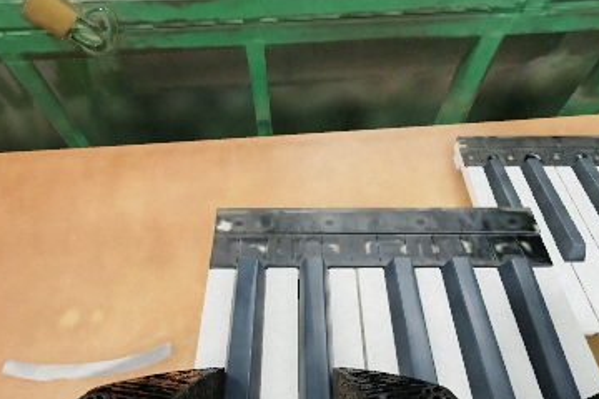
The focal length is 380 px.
- If we only count the gripper's forward direction, how far is the piano key block located at (593, 216) from the fingertips?
[A] 0.123 meters [B] 0.341 meters [C] 0.205 meters
- [A]
- if the hand moves 0.3 meters straight ahead, does it still fall short of the brass padlock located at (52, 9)
[A] Yes [B] No
- [B]
- Where does pixel (258, 325) sit relative to the end effector, in its frame, along all three axes?
[A] 0.009 meters to the left, then 0.020 meters down, then 0.009 meters forward [B] 0.009 meters to the left, then 0.020 meters up, then 0.009 meters forward
- [B]
- how far in front of the tool tip is the thin grey strip located at (25, 371), along the approach
[A] 0.055 meters [B] 0.176 meters [C] 0.314 meters [D] 0.098 meters
- [D]
- In the wrist cam, what up/down offset separates the end effector's pointing axis from the piano key block located at (593, 216)?
[A] 0.076 meters down [B] 0.076 meters up
- [B]
- What planar move lines the claw up with the brass padlock, no forward motion?
[A] 0.189 meters to the left, then 0.244 meters down [B] 0.189 meters to the right, then 0.244 meters down [C] 0.189 meters to the right, then 0.244 meters up [D] 0.189 meters to the left, then 0.244 meters up
- [D]
